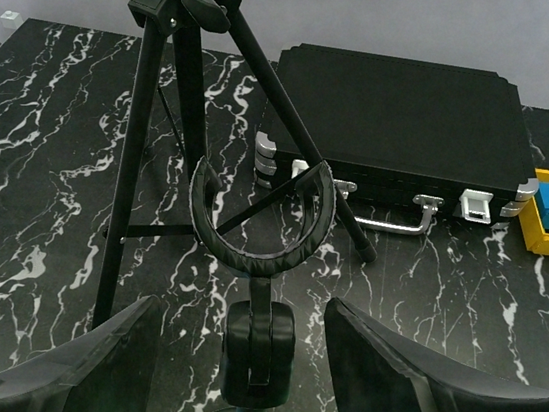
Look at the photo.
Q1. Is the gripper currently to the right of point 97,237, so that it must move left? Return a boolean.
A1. true

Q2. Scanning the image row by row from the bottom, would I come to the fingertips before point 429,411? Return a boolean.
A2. false

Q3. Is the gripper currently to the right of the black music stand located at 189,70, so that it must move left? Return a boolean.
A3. true

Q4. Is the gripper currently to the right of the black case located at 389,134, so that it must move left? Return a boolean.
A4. false

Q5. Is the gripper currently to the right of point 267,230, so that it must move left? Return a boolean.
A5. false

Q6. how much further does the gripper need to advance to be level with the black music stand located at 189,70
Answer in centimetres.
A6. 19.9

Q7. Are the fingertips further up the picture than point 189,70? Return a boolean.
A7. false

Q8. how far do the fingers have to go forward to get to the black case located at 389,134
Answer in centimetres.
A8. 34.2

